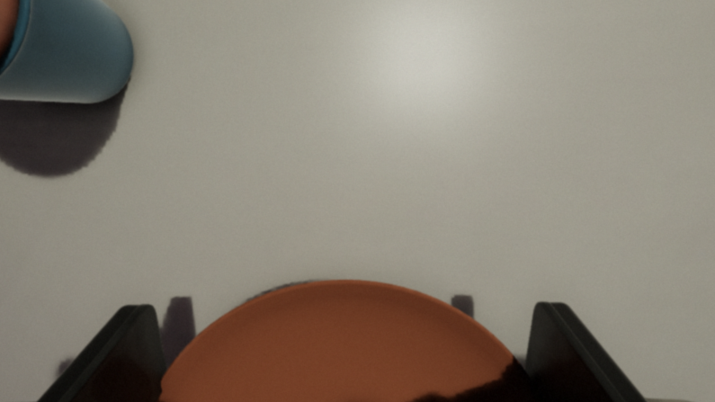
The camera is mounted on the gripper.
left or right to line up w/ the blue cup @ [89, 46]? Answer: Left, as far as I can tell.
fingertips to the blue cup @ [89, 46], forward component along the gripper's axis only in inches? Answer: Roughly 0.8 inches ahead of the tips.
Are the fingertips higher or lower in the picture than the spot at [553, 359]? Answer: The fingertips are higher in the picture.
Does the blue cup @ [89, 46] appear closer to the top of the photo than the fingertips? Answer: Yes.
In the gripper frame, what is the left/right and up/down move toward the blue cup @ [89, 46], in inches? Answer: It's 2.4 inches to the left and 2.4 inches up in the gripper's frame.
